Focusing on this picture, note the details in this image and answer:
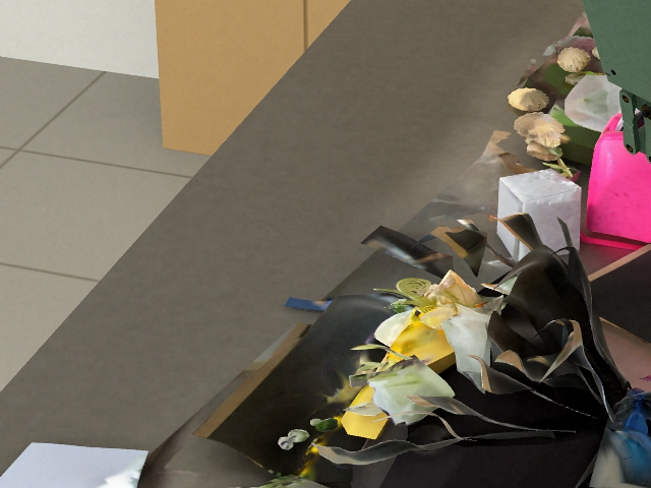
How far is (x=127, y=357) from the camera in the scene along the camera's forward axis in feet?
4.518

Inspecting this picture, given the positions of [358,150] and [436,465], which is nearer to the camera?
[436,465]

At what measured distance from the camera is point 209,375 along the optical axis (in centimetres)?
135.5

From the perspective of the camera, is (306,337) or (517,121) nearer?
(306,337)

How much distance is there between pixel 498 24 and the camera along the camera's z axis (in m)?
1.895

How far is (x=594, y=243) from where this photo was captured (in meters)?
1.513

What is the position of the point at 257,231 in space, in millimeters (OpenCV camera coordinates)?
(-54, -10, 1537)

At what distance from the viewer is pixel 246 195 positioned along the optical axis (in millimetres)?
1589

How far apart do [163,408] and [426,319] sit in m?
0.216

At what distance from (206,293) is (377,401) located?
317 millimetres

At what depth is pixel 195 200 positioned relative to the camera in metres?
1.583

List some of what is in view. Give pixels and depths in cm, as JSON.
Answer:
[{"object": "bouquet", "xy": [522, 401], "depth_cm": 119.7}, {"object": "blue ribbon offcut", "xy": [319, 304], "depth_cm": 143.3}]

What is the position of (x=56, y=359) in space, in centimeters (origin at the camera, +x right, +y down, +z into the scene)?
(-19.2, 8.2, 137.6)

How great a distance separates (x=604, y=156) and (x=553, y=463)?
36.5cm

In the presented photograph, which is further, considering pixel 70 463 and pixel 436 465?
pixel 70 463

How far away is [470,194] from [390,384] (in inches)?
16.93

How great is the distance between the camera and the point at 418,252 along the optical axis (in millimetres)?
1358

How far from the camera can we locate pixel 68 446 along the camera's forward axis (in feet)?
4.174
